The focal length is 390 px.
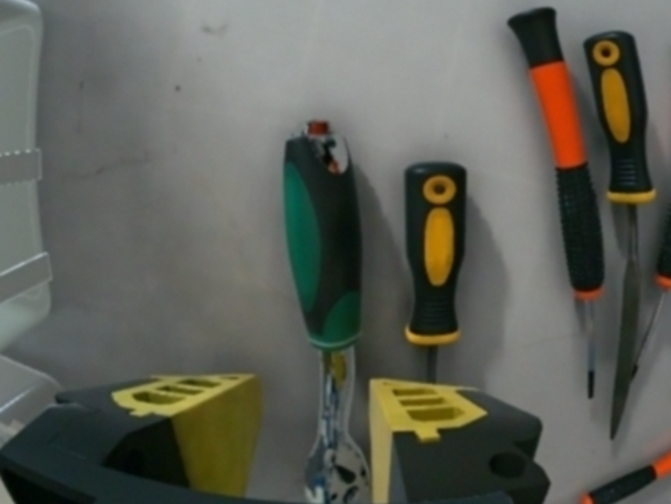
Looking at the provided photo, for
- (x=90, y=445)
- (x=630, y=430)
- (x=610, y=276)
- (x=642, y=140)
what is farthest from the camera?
(x=630, y=430)

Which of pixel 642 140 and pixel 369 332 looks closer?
pixel 642 140

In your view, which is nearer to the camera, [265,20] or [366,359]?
[265,20]

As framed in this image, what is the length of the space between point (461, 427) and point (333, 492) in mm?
100

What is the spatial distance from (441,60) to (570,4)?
0.05 meters

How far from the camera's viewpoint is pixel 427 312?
4.51 inches

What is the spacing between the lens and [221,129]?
11.5 centimetres

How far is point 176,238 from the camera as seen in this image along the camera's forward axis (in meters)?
0.13

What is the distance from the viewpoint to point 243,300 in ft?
0.43

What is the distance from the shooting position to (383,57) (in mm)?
105

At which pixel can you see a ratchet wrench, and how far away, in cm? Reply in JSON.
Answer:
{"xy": [336, 457], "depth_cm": 12.9}

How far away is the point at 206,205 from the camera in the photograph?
123 mm

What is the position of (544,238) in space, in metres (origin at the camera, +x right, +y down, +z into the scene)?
(0.071, -0.004, 0.117)

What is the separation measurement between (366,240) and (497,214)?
44mm

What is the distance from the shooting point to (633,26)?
0.299ft

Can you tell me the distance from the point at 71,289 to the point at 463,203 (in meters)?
0.16

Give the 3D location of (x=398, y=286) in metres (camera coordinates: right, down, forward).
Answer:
(0.021, 0.011, 0.126)

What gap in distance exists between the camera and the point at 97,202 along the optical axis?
0.415ft
